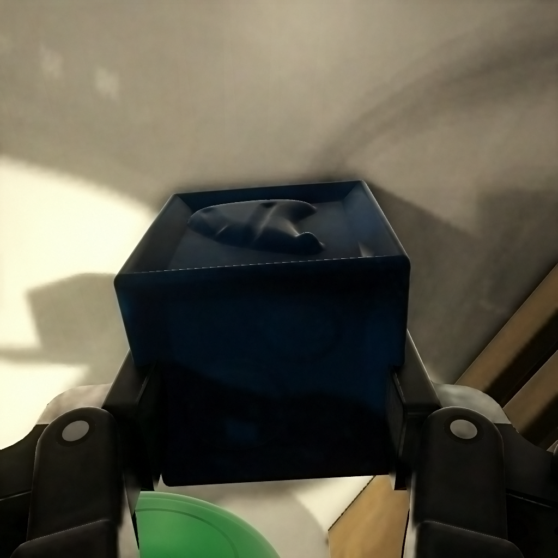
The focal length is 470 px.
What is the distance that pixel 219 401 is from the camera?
0.100 meters

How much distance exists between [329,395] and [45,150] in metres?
0.099

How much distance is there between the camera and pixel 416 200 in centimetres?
13.5

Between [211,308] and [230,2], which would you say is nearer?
[211,308]

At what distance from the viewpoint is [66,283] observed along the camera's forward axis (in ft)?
0.483

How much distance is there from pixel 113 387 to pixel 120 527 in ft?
0.103

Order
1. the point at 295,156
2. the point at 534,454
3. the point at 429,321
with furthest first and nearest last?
the point at 429,321
the point at 295,156
the point at 534,454

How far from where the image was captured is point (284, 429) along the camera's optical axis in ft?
0.349

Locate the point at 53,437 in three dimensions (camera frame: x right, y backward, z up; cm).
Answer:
(-3.5, -7.4, -2.5)

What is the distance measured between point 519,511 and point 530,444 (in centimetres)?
1.2

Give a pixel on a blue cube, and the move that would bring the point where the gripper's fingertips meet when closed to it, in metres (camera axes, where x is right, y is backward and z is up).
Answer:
(239, 283), offset (-0.006, 0.037, 0.013)

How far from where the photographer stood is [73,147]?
0.421 feet

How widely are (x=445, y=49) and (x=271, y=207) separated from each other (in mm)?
58

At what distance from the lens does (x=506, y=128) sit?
12.6 centimetres

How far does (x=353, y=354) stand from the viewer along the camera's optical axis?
0.097 metres

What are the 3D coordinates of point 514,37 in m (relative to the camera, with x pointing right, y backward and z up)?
(0.058, -0.116, 0.059)

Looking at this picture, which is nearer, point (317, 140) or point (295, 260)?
point (295, 260)

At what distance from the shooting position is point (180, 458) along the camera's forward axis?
0.107 metres
